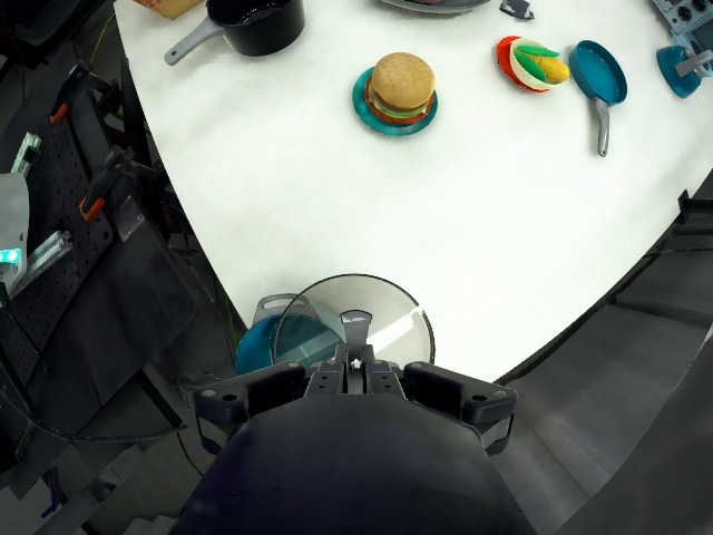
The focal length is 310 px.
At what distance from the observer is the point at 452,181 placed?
13.21 inches

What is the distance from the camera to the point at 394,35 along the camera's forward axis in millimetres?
324

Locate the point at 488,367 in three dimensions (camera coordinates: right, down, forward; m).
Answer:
(0.164, 0.124, 0.348)

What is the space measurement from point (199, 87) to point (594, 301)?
2.014ft

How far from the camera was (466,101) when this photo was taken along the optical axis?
12.97 inches

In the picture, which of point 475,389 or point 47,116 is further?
point 47,116

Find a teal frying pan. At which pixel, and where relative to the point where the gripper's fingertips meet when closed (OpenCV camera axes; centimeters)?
[595, 64], offset (39.0, -39.1, 12.5)

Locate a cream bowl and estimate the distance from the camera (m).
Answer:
[545, 85], 0.287 m

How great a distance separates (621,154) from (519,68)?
224mm

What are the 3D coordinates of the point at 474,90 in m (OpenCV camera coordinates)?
(0.149, -0.223, 0.329)

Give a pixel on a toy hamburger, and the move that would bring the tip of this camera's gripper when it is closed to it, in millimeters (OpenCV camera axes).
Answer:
(387, 94), offset (31, -231, 80)

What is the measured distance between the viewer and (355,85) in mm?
319

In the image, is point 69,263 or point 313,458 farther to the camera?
point 69,263

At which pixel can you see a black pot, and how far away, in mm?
(276, 27), 270 mm

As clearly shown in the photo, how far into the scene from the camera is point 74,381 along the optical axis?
30.9 centimetres

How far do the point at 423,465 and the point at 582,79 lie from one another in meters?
0.52

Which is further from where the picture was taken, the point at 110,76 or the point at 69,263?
the point at 110,76

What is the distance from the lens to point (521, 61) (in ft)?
0.96

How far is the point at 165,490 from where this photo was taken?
118.6 cm

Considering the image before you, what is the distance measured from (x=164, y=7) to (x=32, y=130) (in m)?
0.32

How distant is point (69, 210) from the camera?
0.28 metres
